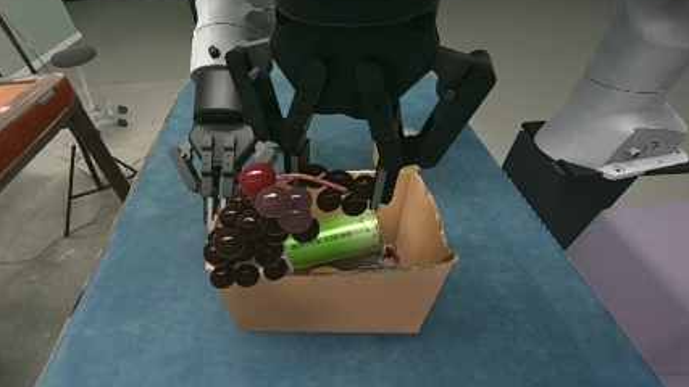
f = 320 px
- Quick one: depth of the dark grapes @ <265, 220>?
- approximately 0.192 meters
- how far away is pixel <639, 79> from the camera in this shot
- approximately 0.571 meters
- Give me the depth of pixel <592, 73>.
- approximately 0.608 meters
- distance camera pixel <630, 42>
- approximately 0.554 meters
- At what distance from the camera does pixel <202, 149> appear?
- approximately 0.327 meters
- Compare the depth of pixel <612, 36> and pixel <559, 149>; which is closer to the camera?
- pixel <612, 36>
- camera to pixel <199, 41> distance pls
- approximately 0.318 meters
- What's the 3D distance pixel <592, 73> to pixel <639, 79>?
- approximately 0.057 meters
